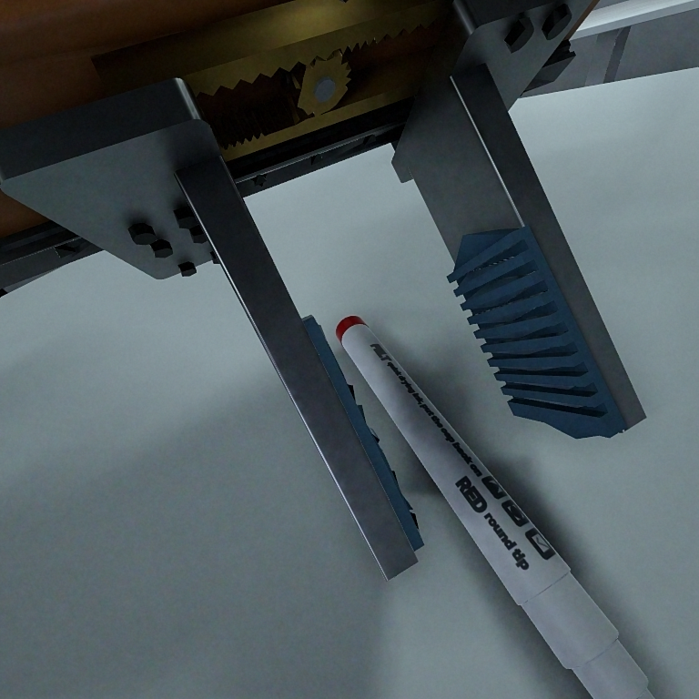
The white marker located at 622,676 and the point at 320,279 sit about 6.5 inches from each other.
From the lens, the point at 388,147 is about 14.5 inches away.
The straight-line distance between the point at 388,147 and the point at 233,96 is 15.3 inches.
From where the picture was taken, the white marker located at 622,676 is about 1.7 inches away.
